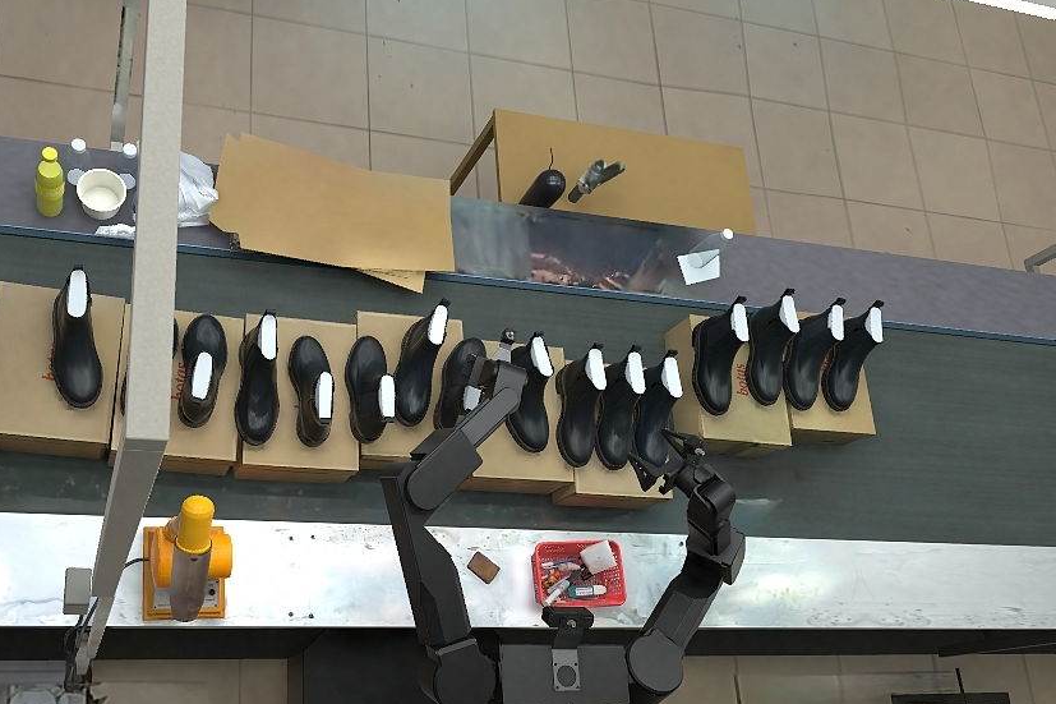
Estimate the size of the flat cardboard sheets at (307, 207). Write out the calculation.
Physical span ≈ 58.9 cm
Opposite edges: (214, 185), (451, 241)
Span in pixels = √((451 - 214)² + (241 - 185)²) = 244 px
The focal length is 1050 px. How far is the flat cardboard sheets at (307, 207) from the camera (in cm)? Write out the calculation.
Depth = focal length · physical span / span in pixels = 1050 · 58.9 / 244 = 253.5 cm
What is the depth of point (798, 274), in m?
2.999
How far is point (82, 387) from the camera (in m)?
2.104
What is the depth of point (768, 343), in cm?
262.5
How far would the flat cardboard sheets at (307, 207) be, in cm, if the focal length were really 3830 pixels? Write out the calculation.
Depth = focal length · physical span / span in pixels = 3830 · 58.9 / 244 = 924.5 cm
